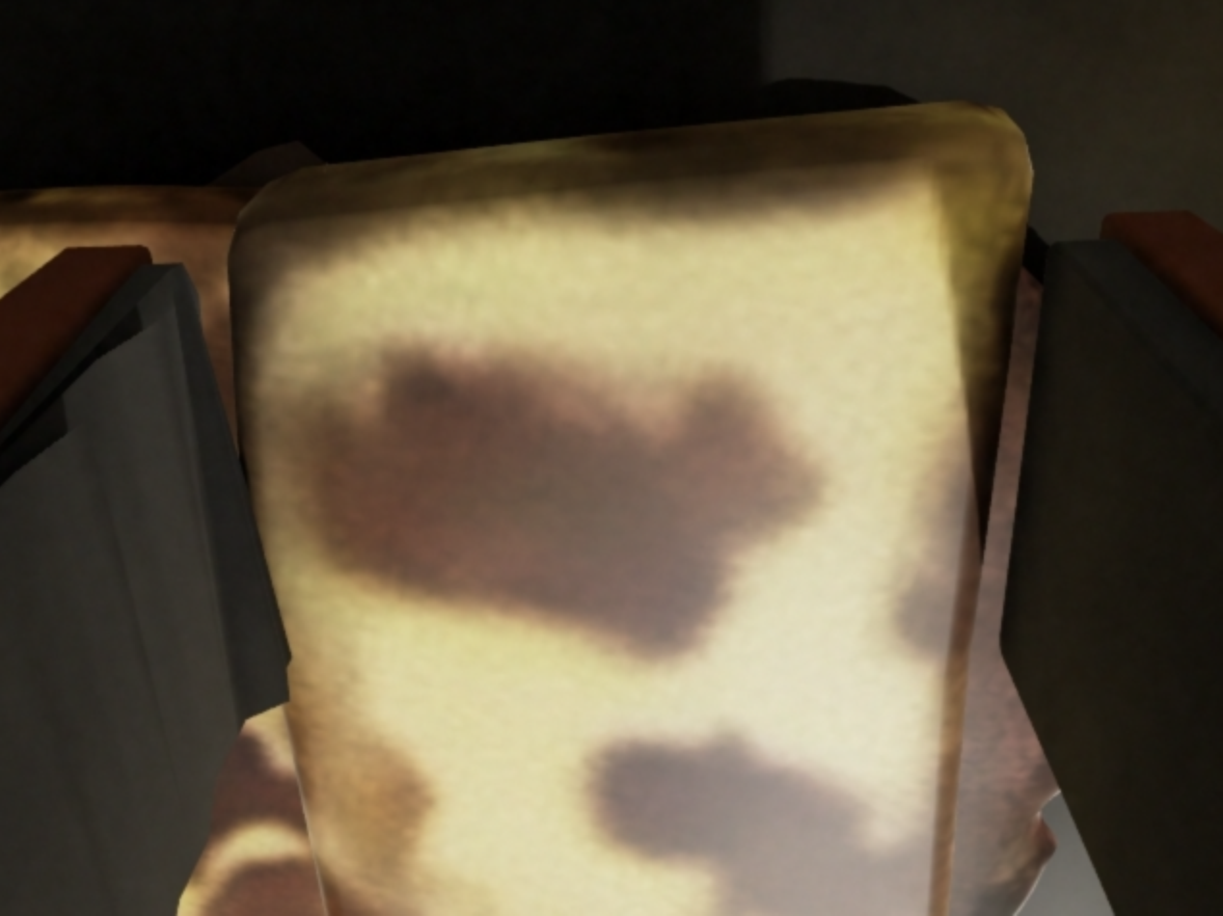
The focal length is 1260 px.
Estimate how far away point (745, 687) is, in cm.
7.4
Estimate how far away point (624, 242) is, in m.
0.061
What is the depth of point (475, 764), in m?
0.076
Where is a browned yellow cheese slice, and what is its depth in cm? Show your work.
Location: (695, 623)
Edges: (252, 508), (989, 508)
Size in the image = 989 − 252 = 737 px
Actual size ≈ 4.0 cm
Depth = focal length × actual size / size in the image = 1260 × 4.0 / 737 = 6.8 cm
